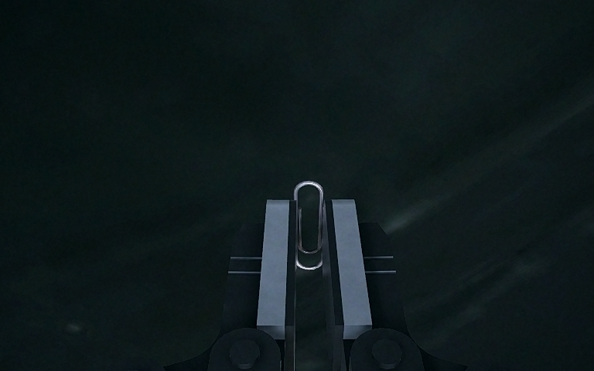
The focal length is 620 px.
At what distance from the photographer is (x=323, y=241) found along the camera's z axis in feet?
0.47

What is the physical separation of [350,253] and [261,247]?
0.02 m

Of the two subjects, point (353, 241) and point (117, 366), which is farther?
point (353, 241)

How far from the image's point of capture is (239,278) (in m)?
0.12

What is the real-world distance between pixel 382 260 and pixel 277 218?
0.94 inches

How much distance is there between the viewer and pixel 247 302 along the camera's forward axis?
4.68 inches

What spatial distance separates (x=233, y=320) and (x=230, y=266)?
0.01 metres

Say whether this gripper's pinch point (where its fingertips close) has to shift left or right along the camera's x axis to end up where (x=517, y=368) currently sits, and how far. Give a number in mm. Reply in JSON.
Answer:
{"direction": "right", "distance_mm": 33}

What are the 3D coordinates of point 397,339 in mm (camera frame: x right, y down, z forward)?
(17, 27, 106)

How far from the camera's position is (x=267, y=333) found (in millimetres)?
111

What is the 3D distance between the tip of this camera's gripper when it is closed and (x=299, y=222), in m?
0.007

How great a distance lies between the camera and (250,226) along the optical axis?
0.14 m

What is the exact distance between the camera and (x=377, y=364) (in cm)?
10.2

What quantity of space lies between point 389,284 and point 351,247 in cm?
1.1

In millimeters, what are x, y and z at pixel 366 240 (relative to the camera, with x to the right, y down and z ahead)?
(15, 12, 132)

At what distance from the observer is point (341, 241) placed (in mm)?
126

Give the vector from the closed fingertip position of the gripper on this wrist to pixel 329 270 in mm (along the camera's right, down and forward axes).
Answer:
(3, 3, -15)

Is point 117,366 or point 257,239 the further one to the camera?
point 257,239

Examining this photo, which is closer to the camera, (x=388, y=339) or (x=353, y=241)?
(x=388, y=339)

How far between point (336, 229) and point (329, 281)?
12mm

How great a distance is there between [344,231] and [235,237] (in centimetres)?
2.4

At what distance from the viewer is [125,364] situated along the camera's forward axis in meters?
0.10

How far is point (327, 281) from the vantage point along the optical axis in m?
0.13

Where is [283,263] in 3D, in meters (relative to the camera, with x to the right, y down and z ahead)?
(-0.003, 0.015, 0.121)
